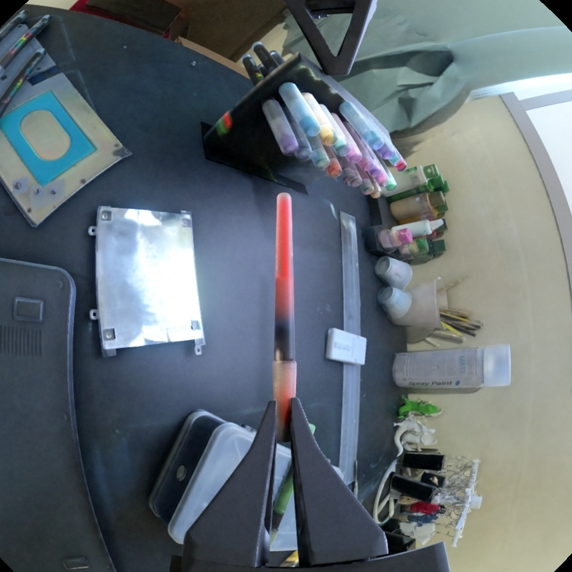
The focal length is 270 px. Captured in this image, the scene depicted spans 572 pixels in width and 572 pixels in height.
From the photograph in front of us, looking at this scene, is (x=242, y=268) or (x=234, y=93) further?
(x=234, y=93)

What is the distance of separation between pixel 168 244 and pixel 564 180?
2.037 feet

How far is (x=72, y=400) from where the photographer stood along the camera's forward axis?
105mm

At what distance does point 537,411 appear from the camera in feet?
0.935

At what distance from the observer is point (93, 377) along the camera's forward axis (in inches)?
5.16

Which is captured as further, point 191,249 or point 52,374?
point 191,249

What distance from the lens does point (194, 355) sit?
0.612 ft

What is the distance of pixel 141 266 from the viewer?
6.27 inches

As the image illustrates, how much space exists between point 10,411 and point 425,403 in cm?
59.1

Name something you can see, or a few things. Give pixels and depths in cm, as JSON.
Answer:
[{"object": "paint marker", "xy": [364, 123], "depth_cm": 16.4}, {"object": "silver drive cover", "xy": [164, 266], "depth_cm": 17.2}, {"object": "white keychain stand", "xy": [414, 463], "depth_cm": 36.5}, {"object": "red pen", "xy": [283, 374], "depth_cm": 11.6}, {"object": "white spray can", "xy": [467, 373], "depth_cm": 32.8}]

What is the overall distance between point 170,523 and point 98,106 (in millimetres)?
304

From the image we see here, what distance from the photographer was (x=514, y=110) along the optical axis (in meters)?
0.322

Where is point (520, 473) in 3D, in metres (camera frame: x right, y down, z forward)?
(0.443, 0.349, 0.272)

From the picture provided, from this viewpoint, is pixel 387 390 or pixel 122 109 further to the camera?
pixel 387 390

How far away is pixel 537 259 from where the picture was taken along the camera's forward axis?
32.1cm

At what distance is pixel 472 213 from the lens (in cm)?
41.6

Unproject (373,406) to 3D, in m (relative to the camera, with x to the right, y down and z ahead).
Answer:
(0.132, 0.182, 0.363)

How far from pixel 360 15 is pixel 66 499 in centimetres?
35.2
